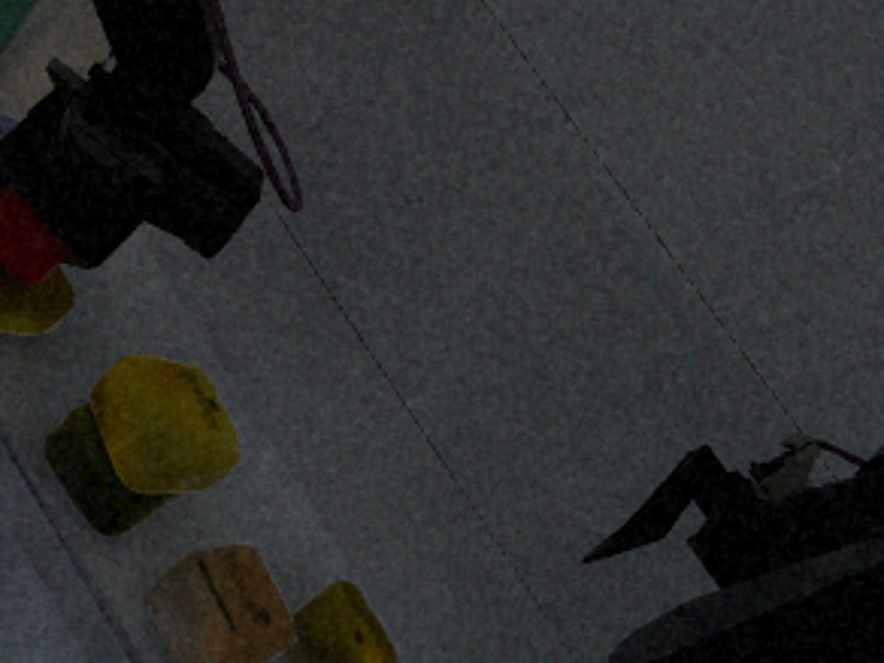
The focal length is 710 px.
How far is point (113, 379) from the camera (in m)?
0.558
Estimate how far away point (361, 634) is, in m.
0.691
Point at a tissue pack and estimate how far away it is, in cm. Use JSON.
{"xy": [225, 637], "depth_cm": 55.3}
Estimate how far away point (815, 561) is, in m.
0.260
